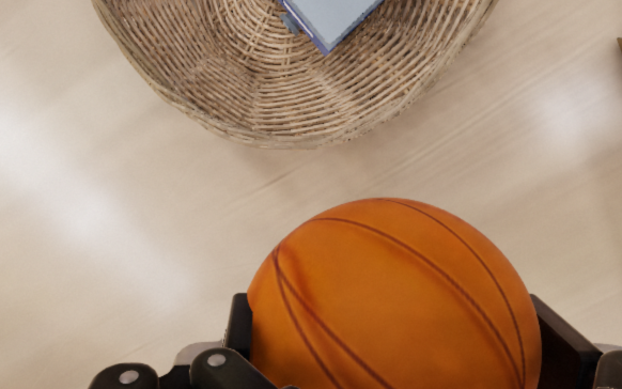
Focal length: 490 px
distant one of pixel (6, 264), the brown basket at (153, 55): Pixel (6, 264).
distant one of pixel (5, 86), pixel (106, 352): Pixel (106, 352).
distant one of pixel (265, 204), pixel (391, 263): Pixel (265, 204).
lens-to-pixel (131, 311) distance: 25.6 centimeters.
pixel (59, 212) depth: 24.0 centimeters.
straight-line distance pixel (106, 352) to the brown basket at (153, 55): 17.0 centimeters.
